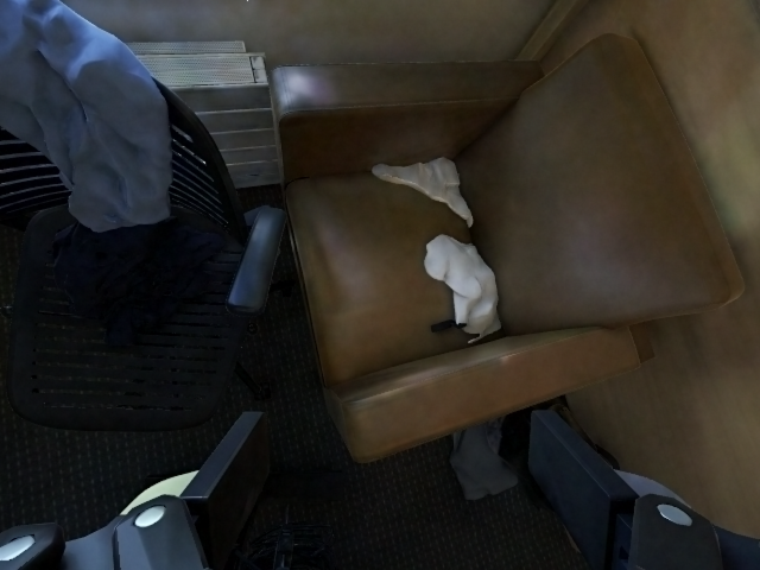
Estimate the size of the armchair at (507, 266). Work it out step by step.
True span ≈ 76.9 cm
Edges: (436, 61), (553, 397)
Span in pixels = √((553 - 436)² + (397 - 61)²) = 356 px
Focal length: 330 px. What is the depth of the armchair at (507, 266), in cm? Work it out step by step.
Depth = focal length · true span / span in pixels = 330 · 76.9 / 356 = 71.3 cm
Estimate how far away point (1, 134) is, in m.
0.482
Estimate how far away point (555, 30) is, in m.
0.867
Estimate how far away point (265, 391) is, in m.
1.115
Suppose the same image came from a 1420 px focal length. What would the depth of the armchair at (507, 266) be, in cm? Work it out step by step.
Depth = focal length · true span / span in pixels = 1420 · 76.9 / 356 = 306.7 cm
